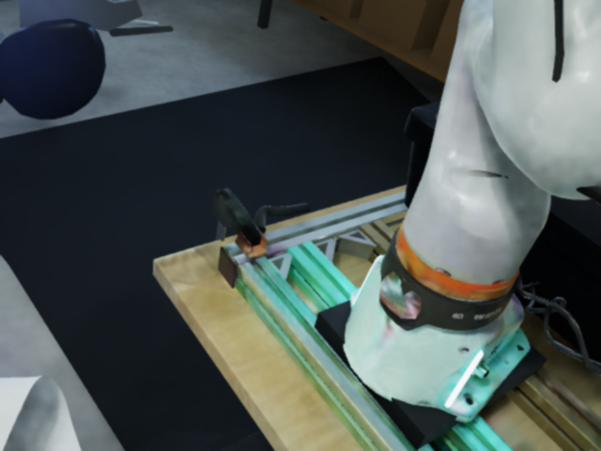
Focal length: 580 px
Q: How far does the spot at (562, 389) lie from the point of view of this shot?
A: 66.1 cm
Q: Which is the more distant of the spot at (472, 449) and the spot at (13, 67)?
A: the spot at (13, 67)
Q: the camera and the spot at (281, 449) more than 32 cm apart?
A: yes
